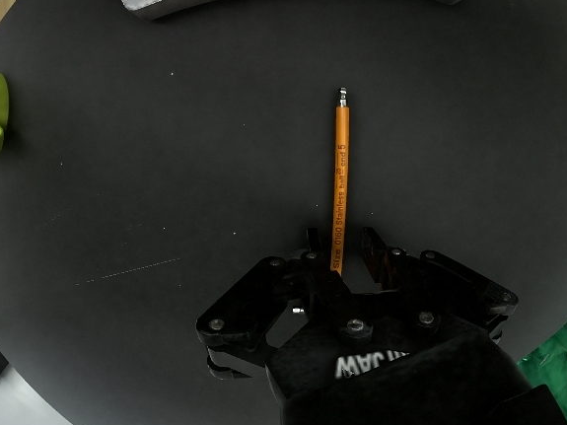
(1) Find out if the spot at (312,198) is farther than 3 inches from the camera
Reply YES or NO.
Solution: YES
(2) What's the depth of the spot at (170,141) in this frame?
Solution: 6.1 inches
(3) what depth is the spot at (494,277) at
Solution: 7.5 inches
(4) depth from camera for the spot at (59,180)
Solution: 6.4 inches
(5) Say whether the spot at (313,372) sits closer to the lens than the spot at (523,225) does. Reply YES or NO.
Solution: YES
